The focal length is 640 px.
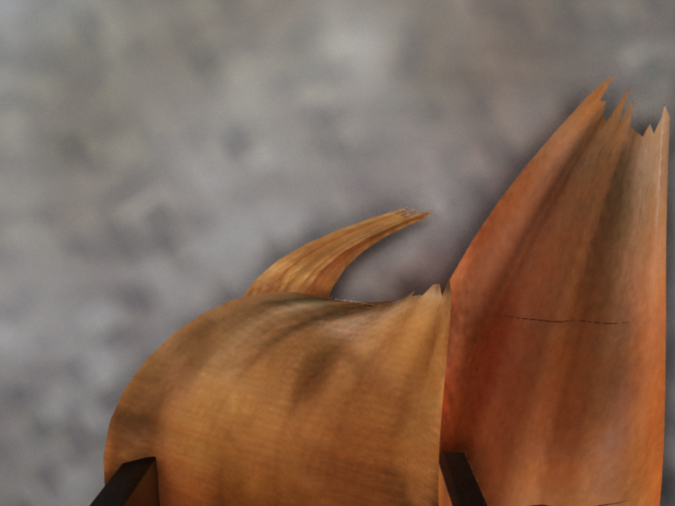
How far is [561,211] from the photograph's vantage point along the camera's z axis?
6.00 inches

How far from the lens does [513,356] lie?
15.3cm

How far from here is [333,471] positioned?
142 millimetres

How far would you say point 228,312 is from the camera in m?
0.144

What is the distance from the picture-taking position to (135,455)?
145 millimetres

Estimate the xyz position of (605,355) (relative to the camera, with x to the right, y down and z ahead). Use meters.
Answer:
(0.064, 0.024, 0.155)

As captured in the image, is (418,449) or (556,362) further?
(556,362)

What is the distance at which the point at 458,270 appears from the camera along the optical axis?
162 mm

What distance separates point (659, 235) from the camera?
0.531 ft

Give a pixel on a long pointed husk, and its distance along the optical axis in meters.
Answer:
(314, 269), 0.170 meters

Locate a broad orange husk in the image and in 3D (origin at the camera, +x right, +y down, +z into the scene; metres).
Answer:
[271, 467], at (-0.015, 0.049, 0.146)

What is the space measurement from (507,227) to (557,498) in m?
0.066

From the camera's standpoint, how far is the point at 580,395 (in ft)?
0.508

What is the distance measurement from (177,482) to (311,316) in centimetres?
5.0

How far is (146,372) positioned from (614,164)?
118 millimetres

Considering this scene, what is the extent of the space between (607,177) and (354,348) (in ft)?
0.236

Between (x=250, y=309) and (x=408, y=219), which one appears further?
(x=408, y=219)

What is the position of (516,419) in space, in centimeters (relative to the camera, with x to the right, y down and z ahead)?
(4.2, 3.9, 15.2)
